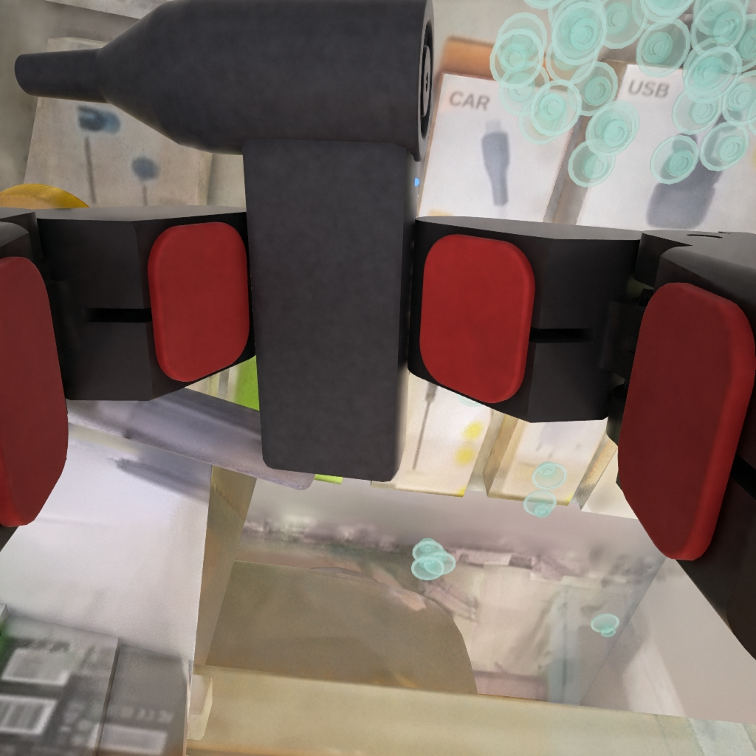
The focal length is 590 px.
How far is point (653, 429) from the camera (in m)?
0.082
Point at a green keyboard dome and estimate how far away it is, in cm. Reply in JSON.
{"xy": [703, 76], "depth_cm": 15.5}
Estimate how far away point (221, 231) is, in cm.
13.3
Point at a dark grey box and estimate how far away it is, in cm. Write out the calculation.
Pixel: (149, 692)
Edge pixels: (110, 699), (188, 716)
Size in pixels = sqrt((188 - 110)**2 + (716 - 699)**2) = 80 px
Physical size ~ 3.9 cm
Distance = focal length * physical size / size in pixels = 590 * 3.9 / 80 = 28.8 cm
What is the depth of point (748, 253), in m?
0.085
